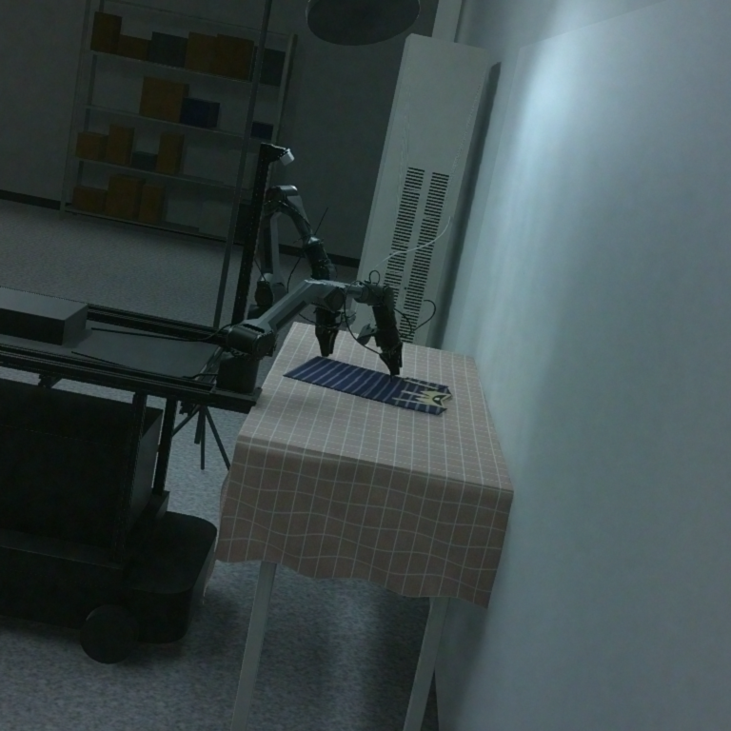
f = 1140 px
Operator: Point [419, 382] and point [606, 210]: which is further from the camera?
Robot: point [419, 382]
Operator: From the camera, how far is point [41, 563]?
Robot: 2.87 m
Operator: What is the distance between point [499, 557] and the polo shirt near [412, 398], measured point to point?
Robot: 0.66 m
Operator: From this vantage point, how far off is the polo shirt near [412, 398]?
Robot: 3.02 m
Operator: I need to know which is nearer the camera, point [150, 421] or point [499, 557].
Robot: point [499, 557]
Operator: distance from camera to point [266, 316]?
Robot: 2.77 m
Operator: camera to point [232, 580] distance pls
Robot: 3.50 m
